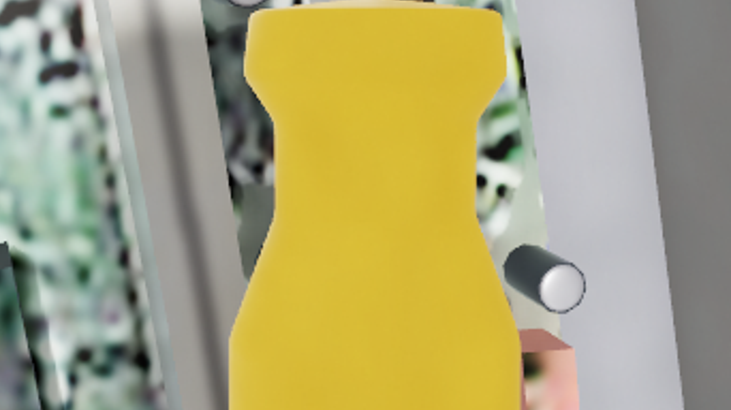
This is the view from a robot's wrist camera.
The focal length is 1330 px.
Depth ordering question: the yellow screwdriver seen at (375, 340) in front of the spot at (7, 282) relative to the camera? yes
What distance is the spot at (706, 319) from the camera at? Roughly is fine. 15 cm
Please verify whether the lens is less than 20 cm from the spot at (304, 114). yes
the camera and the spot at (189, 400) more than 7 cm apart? yes
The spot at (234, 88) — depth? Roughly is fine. 13 cm
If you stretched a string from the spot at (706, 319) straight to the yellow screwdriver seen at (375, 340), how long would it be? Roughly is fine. 8 cm
